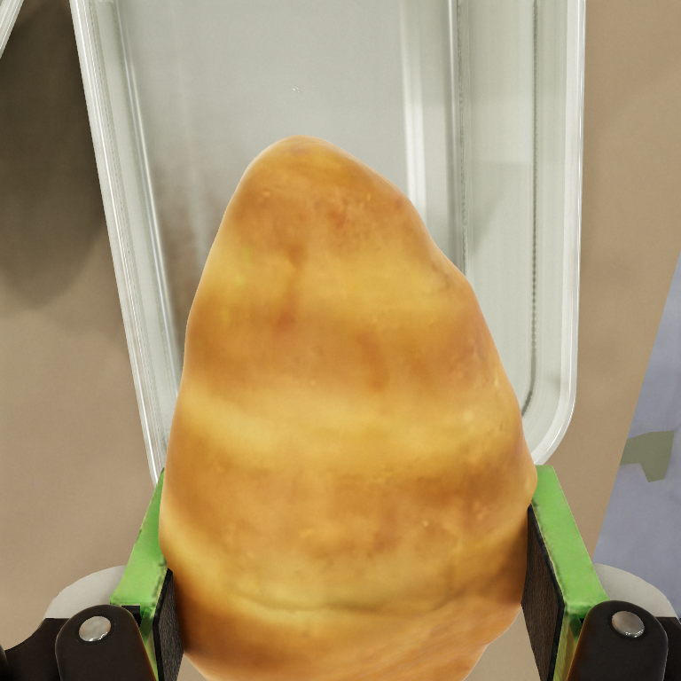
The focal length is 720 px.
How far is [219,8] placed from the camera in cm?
21.6

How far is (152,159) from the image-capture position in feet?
0.729

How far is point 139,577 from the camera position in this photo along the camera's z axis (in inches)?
4.68

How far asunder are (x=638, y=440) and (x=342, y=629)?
58.31 inches

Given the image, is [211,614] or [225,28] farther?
[225,28]

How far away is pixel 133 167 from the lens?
213 millimetres

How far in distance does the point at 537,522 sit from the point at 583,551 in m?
0.010

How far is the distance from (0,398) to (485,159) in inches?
6.92

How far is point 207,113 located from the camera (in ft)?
0.730

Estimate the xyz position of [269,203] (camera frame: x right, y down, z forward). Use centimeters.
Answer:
(-1.0, -1.9, 10.1)

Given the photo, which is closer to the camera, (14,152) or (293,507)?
(293,507)

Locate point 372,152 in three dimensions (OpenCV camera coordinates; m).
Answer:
(0.011, -0.063, 0.241)

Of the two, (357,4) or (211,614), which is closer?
(211,614)

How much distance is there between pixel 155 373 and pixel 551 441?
122 mm

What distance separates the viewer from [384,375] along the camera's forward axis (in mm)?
104

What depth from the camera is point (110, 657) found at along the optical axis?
0.336ft

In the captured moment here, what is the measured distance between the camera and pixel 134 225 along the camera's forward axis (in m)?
0.198
